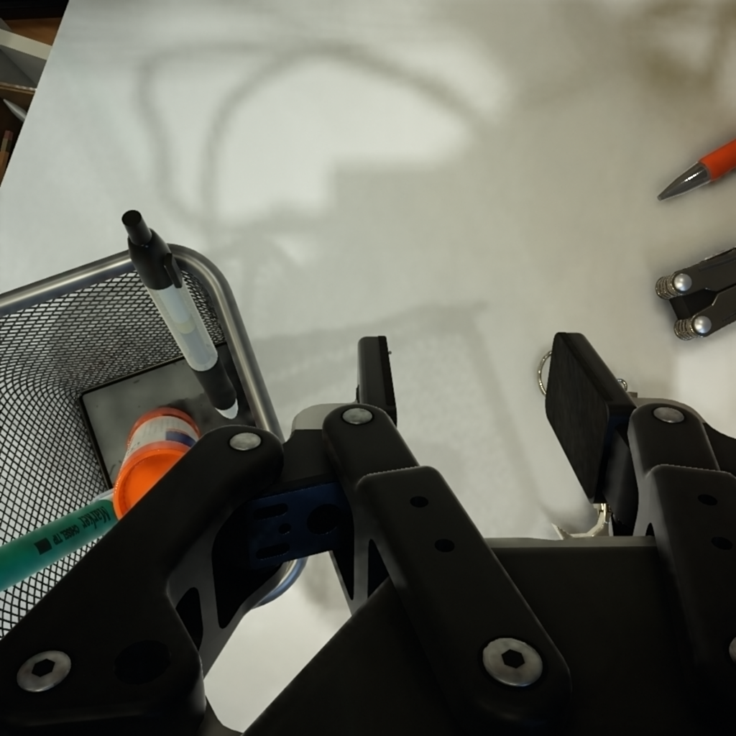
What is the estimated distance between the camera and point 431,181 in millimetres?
309

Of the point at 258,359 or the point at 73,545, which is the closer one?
the point at 73,545

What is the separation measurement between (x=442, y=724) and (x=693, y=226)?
288 mm

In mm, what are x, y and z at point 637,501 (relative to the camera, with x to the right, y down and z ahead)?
(47, 23, 128)

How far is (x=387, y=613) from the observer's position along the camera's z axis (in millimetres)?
86

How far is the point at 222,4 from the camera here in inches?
12.23

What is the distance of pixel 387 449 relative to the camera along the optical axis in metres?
0.114

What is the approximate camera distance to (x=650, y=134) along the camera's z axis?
0.312 m

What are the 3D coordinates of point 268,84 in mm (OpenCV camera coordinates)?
(-42, -120, 309)

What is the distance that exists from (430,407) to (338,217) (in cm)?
8.8

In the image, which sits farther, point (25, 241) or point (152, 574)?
point (25, 241)

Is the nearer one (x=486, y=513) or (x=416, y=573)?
(x=416, y=573)

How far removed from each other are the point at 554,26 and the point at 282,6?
0.116 metres

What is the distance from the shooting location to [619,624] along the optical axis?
0.085 meters

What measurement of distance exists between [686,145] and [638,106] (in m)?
0.026

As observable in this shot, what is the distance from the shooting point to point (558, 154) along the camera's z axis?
311mm

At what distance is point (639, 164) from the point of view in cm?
31.1
